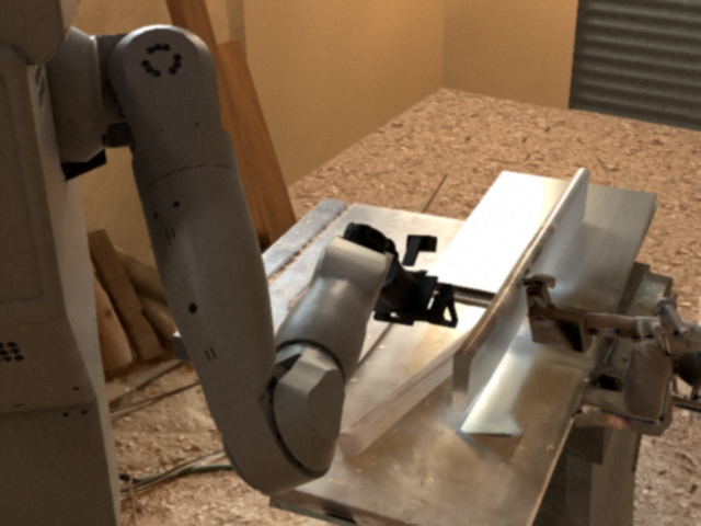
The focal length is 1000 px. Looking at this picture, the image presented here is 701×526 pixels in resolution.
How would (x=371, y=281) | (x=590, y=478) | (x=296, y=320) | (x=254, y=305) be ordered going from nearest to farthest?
(x=254, y=305), (x=296, y=320), (x=371, y=281), (x=590, y=478)

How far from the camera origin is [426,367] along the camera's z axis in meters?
1.597

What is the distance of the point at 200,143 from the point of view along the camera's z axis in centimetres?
108.3

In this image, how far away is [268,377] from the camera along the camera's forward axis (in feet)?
3.380

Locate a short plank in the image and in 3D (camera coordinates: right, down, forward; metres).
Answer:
(145, 345), at (-0.680, 0.274, 3.306)

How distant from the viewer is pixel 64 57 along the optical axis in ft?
3.542

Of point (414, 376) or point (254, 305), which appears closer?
point (254, 305)

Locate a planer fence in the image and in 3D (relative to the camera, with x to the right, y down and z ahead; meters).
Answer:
(509,301), at (0.255, 0.062, 1.598)

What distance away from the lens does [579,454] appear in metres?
1.607

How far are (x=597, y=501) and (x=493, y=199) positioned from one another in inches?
29.83

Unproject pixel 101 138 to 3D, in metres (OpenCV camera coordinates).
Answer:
(-0.285, -0.142, 1.140)

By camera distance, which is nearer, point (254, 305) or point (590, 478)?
point (254, 305)

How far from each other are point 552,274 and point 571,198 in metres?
0.154

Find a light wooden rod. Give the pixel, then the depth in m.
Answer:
(355, 439), 1.434 m

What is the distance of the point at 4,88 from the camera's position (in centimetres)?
89.2

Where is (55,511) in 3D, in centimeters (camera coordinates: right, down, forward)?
(-39.0, 32.7, 131.7)

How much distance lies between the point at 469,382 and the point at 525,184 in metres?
0.954

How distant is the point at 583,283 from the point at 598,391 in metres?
0.364

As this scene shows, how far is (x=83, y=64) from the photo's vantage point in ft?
3.572

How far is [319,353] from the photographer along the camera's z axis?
1.129 m
